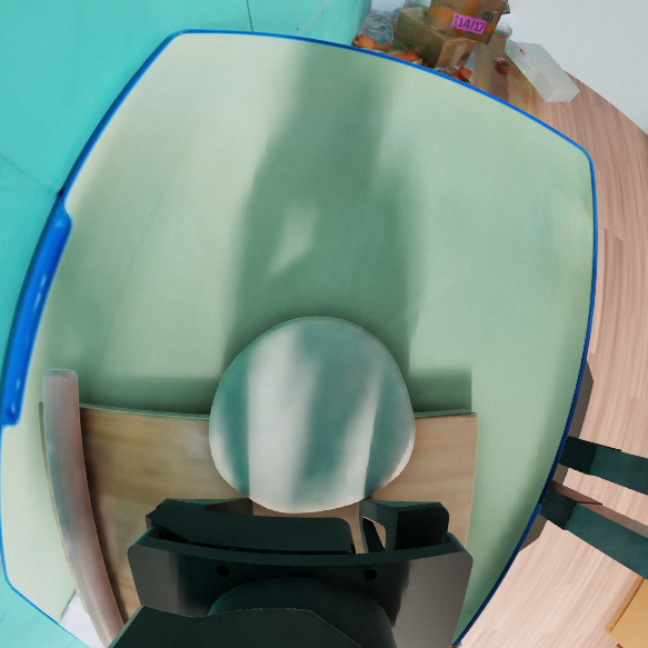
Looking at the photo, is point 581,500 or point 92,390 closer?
point 92,390

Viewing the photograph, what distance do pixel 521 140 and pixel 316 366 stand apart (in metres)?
0.257

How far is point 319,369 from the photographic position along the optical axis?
166 mm

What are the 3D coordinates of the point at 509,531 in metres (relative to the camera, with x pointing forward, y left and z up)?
(0.184, -0.141, -0.156)

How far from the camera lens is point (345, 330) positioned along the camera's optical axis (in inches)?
6.72

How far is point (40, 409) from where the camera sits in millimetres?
167

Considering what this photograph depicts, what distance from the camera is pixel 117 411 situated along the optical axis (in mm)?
171

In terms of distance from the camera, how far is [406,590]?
70 mm

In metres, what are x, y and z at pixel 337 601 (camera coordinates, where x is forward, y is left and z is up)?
(0.061, -0.004, -0.069)

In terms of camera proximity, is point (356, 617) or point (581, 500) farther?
point (581, 500)

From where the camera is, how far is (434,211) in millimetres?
206

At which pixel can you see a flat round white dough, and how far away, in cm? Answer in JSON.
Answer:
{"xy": [306, 404], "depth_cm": 16.4}

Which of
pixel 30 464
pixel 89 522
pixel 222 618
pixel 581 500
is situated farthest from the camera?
pixel 581 500

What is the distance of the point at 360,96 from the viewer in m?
0.215

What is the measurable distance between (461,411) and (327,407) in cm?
8.3

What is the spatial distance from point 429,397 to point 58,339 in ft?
0.879

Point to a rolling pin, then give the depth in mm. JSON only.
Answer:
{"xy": [73, 534], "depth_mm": 135}

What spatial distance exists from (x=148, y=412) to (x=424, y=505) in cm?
16.3

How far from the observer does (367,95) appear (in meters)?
0.216
